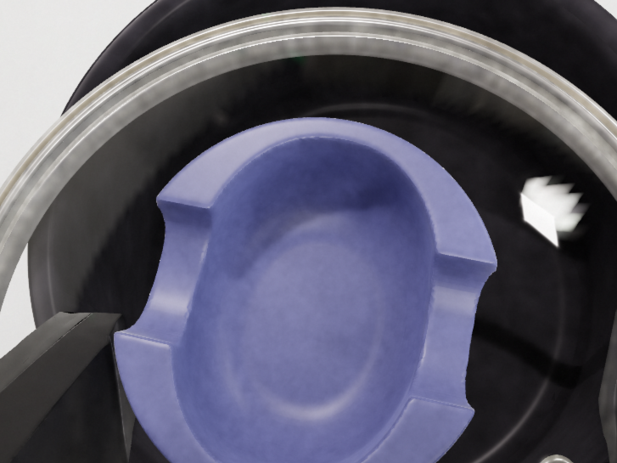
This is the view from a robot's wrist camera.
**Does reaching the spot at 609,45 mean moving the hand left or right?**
Going by the photo, right.

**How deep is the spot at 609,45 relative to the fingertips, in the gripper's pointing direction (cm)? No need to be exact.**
Roughly 8 centimeters ahead of the tips.

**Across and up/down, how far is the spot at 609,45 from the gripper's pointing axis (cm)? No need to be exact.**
You'd move 6 centimeters to the right and 4 centimeters up.

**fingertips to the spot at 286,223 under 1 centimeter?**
no

